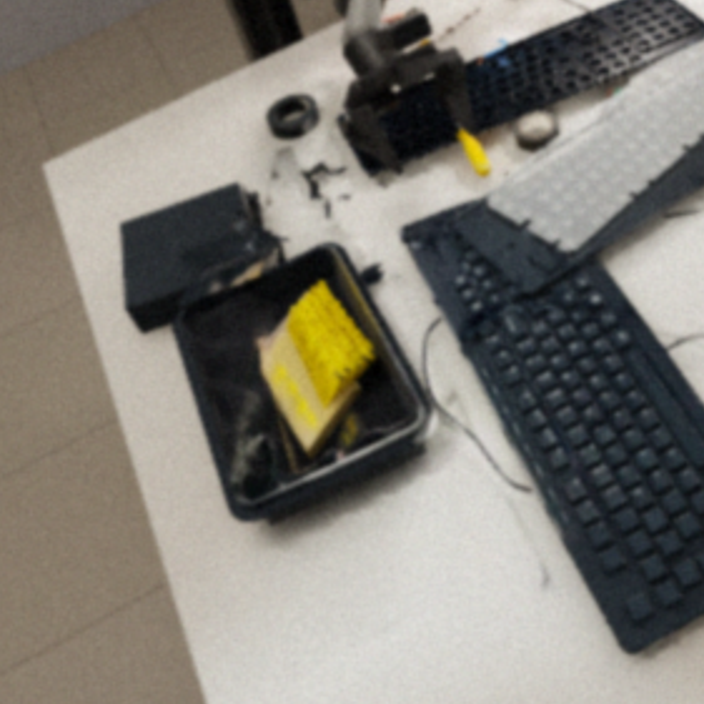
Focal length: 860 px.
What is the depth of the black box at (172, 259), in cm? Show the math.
Physical span: about 17.3 cm
Opposite edges: (123, 286), (260, 211)
Apparent span = sqrt((260 - 123)^2 + (286 - 211)^2) = 156 px
Depth = focal length * physical span / apparent span = 860 * 17.3 / 156 = 95.4 cm
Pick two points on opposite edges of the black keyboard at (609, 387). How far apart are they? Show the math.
Physical span: about 15.8 cm
Opposite edges: (510, 445), (668, 354)
Apparent span = sqrt((668 - 510)^2 + (445 - 354)^2) = 182 px
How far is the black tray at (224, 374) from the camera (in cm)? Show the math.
Physical span: about 18.7 cm
Opposite edges: (203, 428), (395, 338)
Apparent span = sqrt((395 - 203)^2 + (428 - 338)^2) = 212 px
Depth = focal length * physical span / apparent span = 860 * 18.7 / 212 = 75.9 cm
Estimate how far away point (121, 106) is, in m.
2.60
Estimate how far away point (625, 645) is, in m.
0.59
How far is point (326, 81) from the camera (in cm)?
113.2
